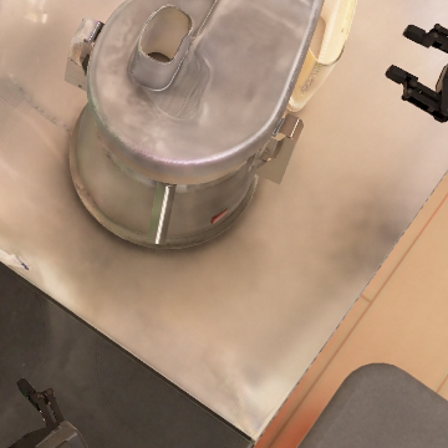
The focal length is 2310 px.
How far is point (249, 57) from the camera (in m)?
2.29
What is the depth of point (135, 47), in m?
2.29
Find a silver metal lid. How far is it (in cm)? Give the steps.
Pixel: (159, 126)
Edges: (86, 88), (294, 88)
Apparent size = 294 - 86 = 208 px
Real size ≈ 20.6 cm
Depth = focal length * real size / apparent size = 2310 * 20.6 / 208 = 228.8 cm
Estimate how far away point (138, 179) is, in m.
2.35
